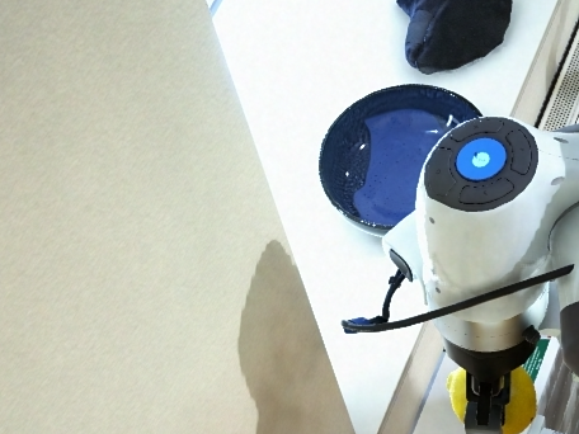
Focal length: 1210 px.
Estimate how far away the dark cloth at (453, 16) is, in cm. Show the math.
Physical size: about 12.0 cm
Edges: (408, 24), (511, 7)
Apparent size = sqrt((511 - 408)^2 + (24 - 7)^2) = 104 px
Distance from the camera = focal length * physical size / apparent size = 1210 * 12.0 / 104 = 139.6 cm
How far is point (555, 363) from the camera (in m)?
1.416
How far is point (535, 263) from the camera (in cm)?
78.6
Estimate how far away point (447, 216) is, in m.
0.743
